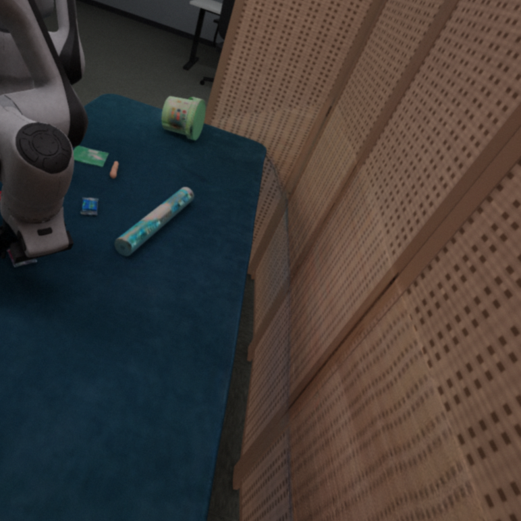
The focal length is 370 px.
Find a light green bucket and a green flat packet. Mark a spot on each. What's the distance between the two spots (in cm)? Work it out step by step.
Light green bucket: pixel (170, 118), depth ≈ 131.2 cm
Green flat packet: pixel (89, 154), depth ≈ 109.9 cm
Offset in the image plane ≈ 27.6 cm
Depth offset = 131.2 - 109.9 = 21.3 cm
Straight-line distance = √(offset in the image plane² + depth offset²) = √(27.6² + 21.3²) = 34.9 cm
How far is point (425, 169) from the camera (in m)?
0.679
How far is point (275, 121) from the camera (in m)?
1.523
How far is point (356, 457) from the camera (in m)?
0.625
